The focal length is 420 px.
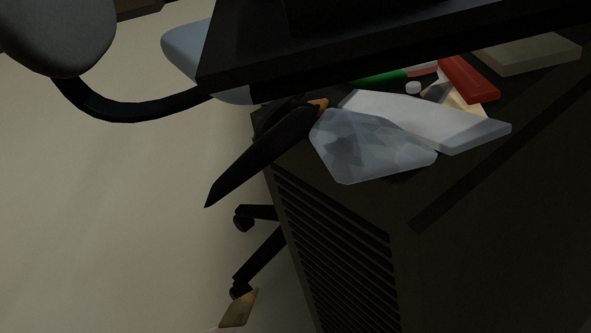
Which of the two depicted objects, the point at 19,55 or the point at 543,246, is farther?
the point at 19,55

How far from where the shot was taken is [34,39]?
24.04 inches

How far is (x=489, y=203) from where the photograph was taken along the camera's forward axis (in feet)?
1.159

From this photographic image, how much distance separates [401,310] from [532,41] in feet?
0.921

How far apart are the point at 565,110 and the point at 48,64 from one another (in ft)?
2.223

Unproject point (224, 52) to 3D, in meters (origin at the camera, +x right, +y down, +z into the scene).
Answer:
(-0.030, -0.049, 0.180)

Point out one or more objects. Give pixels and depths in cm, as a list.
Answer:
- plastic bag [362,136]: 32.1 cm

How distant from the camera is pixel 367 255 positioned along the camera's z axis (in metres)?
0.383

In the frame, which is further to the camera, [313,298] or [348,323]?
[313,298]

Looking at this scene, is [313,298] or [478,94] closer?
[478,94]

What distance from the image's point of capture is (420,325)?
370 mm

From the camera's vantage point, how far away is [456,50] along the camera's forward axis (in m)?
0.190

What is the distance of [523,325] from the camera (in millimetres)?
552

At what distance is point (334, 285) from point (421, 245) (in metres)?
0.205

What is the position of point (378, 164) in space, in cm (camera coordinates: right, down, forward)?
(5.9, -0.1, 29.8)

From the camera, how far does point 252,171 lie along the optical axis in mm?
324

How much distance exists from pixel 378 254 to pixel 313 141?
0.114 meters

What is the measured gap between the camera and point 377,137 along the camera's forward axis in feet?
1.038
